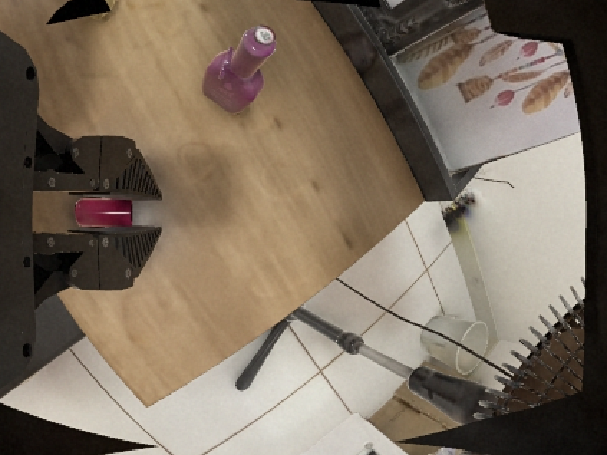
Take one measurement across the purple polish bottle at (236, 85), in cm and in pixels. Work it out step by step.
Real span ≈ 3.5 cm
Endpoints: (208, 64), (255, 99)
Span in pixels = √((255 - 208)² + (99 - 64)²) = 59 px
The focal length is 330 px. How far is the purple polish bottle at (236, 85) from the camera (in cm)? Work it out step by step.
Depth = focal length × real span / span in pixels = 330 × 3.5 / 59 = 19.6 cm
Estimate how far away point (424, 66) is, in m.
0.246
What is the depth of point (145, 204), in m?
0.208
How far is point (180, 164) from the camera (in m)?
0.217
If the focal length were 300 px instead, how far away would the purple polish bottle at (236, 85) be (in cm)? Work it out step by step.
Depth = focal length × real span / span in pixels = 300 × 3.5 / 59 = 17.8 cm
